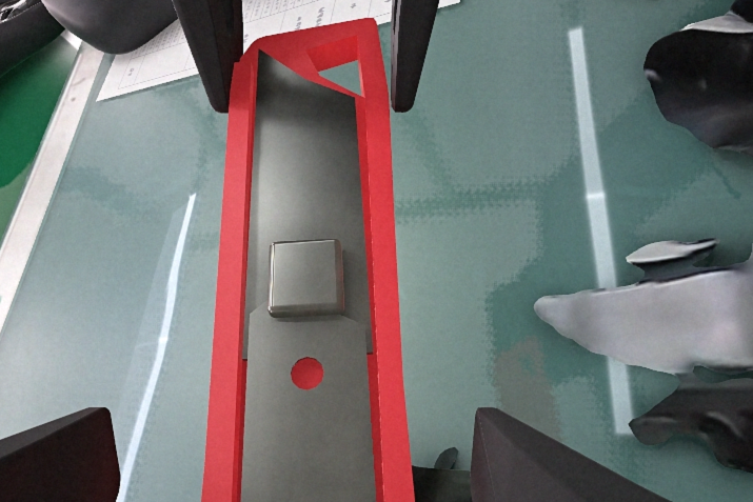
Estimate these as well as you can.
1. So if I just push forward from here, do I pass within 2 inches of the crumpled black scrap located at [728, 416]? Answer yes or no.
no
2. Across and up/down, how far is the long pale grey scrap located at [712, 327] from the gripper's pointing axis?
right 4.9 inches / down 1.0 inches
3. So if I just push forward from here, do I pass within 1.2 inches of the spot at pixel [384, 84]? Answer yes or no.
no
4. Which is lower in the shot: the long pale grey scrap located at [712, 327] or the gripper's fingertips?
the gripper's fingertips
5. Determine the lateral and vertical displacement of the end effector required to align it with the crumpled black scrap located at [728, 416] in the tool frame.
right 4.6 inches / down 1.6 inches
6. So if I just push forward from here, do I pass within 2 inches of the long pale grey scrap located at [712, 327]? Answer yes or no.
no
